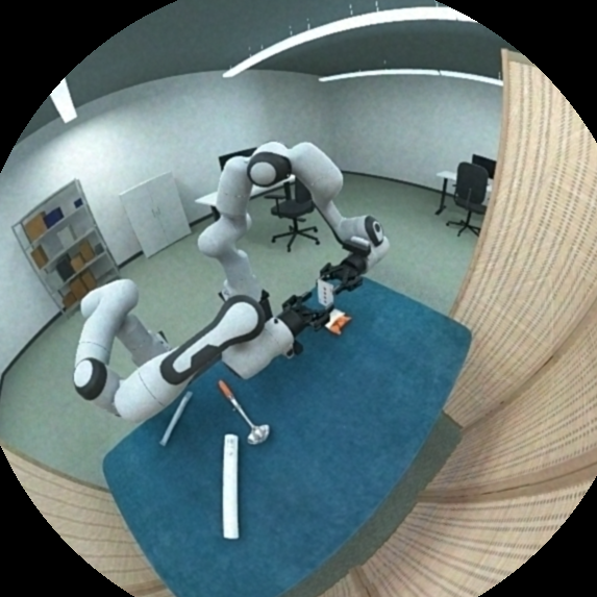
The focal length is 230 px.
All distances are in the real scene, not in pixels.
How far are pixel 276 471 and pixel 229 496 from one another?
149 millimetres

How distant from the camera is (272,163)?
0.514m

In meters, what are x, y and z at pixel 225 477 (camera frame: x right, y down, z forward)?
(-0.199, 0.469, 0.459)

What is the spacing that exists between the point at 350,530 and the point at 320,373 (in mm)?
498

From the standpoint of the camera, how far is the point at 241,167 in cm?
58.0

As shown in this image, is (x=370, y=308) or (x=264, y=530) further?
(x=370, y=308)

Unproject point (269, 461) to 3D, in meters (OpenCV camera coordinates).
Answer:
(-0.085, 0.445, 0.522)

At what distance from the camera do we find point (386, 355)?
0.738 metres

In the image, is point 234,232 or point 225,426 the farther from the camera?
point 234,232

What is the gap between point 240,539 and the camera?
34.5cm

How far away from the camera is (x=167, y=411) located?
65.3 centimetres

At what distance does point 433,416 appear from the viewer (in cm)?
54.5

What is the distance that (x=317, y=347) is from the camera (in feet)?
2.636

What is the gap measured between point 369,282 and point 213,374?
777 millimetres

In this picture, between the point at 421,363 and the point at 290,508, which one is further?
the point at 421,363

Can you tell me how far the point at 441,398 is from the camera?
1.908ft

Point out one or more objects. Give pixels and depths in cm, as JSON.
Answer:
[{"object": "ladle", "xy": [256, 432], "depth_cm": 58.8}, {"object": "white roll", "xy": [229, 447], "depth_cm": 52.6}]

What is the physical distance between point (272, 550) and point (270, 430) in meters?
0.361
